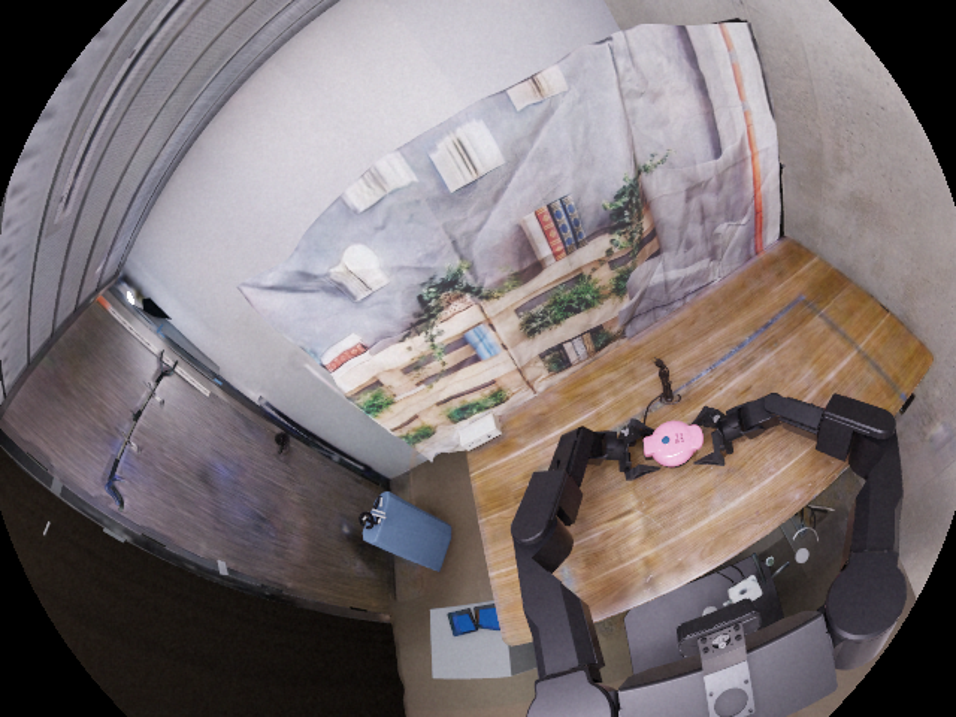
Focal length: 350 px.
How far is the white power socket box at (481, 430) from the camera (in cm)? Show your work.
Physical size ≈ 14.8 cm
Edges: (460, 442), (498, 422)
Apparent size = sqrt((498 - 460)^2 + (442 - 422)^2) = 43 px
Depth = focal length * physical size / apparent size = 350 * 14.8 / 43 = 120.5 cm
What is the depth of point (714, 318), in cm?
91.6
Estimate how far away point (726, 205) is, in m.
0.783
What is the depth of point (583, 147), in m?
0.655
